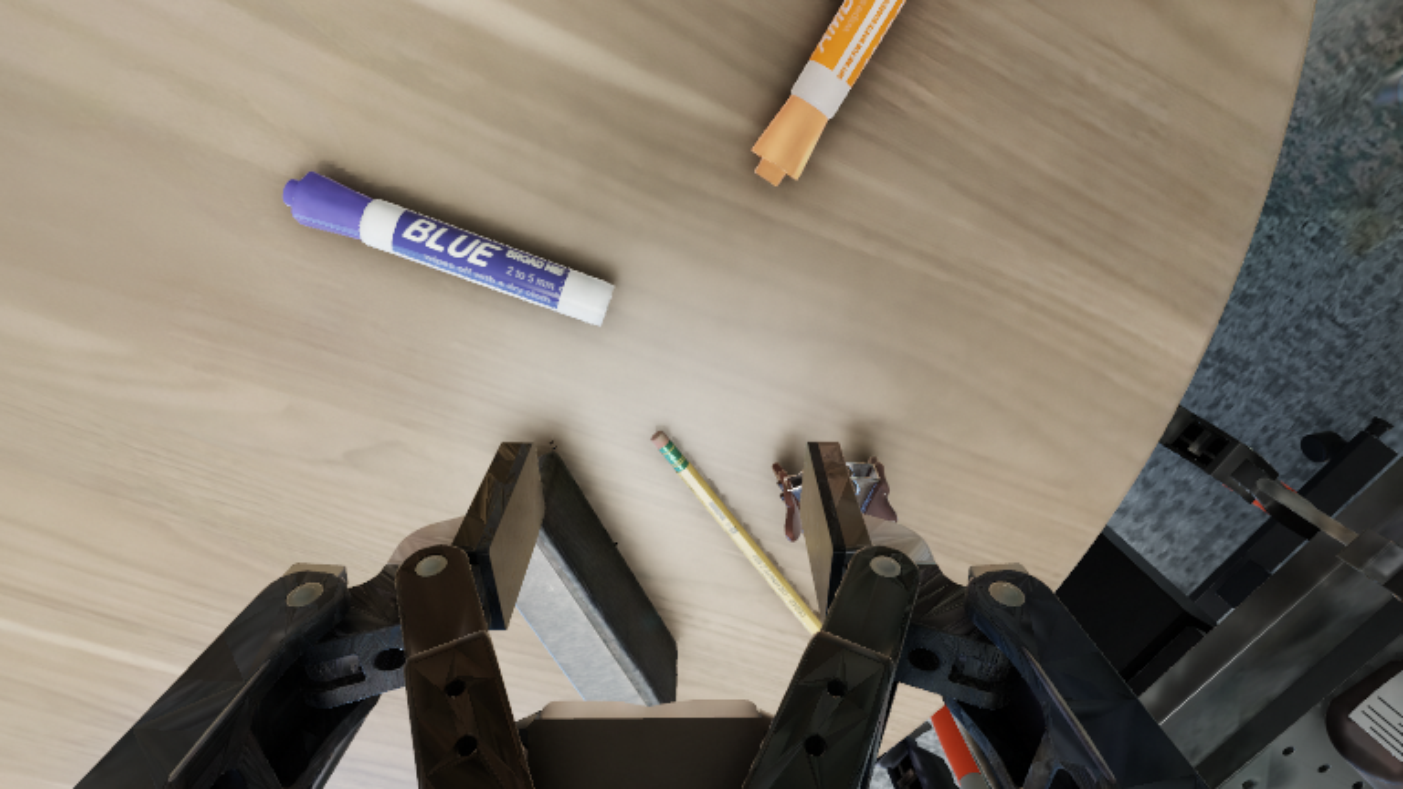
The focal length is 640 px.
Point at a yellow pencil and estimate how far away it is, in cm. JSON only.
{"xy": [715, 510], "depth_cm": 29.2}
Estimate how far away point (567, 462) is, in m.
0.289
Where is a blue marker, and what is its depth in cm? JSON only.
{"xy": [508, 278], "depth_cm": 23.9}
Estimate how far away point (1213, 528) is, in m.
1.196
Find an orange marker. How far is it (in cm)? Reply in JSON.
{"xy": [828, 79], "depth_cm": 21.6}
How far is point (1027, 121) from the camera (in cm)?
24.0
